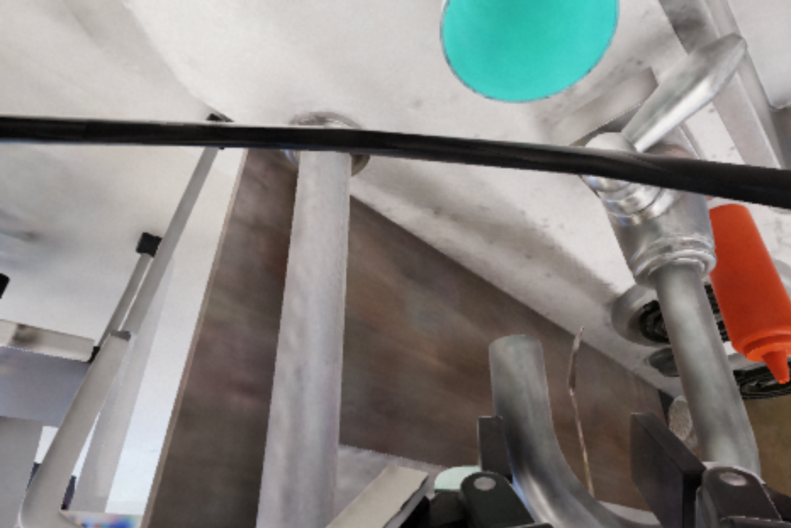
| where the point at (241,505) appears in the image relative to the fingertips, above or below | below |
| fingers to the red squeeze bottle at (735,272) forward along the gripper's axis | 139 mm |
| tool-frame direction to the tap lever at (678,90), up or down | up |
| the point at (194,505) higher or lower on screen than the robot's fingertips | lower |
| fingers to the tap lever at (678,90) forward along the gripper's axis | 57 mm |
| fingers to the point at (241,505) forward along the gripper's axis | 14 mm |
